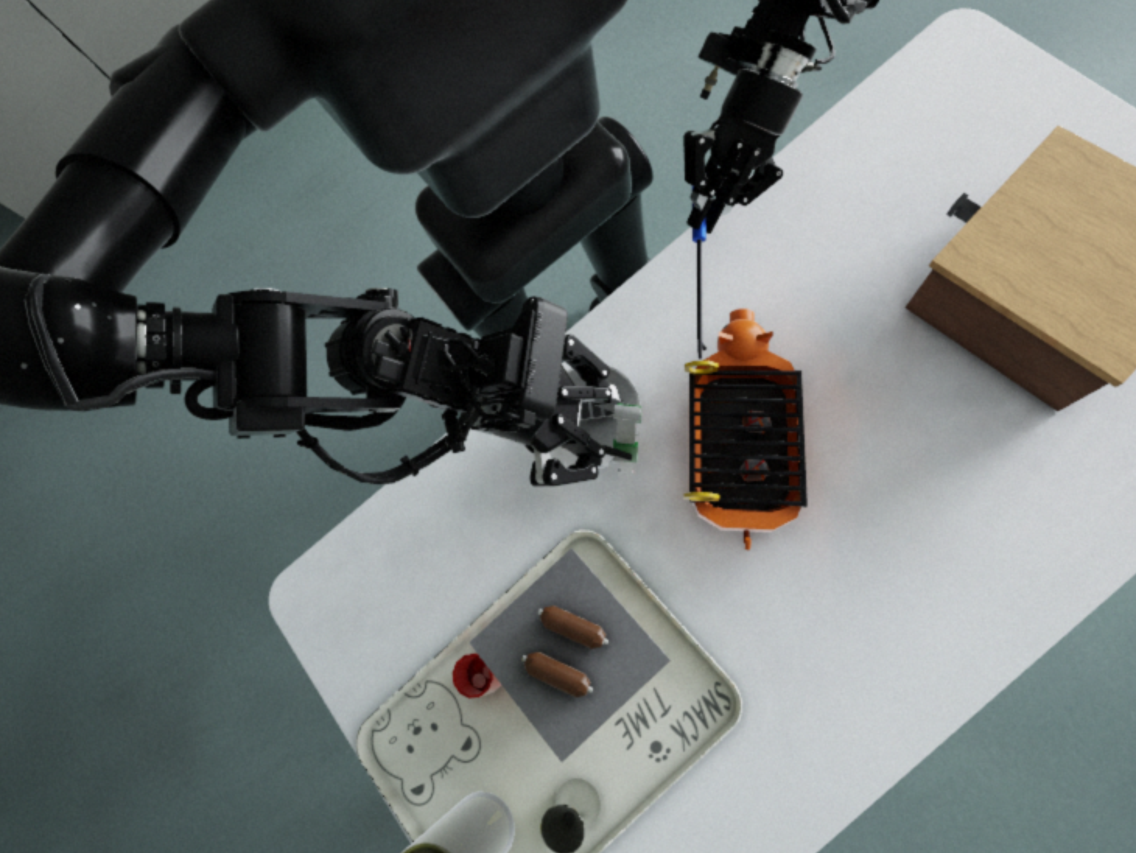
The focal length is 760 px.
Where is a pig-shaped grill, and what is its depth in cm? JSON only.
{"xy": [744, 341], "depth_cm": 85.8}
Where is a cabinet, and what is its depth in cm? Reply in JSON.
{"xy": [1080, 288], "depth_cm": 74.5}
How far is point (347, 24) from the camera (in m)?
0.54
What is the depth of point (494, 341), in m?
0.56
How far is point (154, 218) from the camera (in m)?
0.53
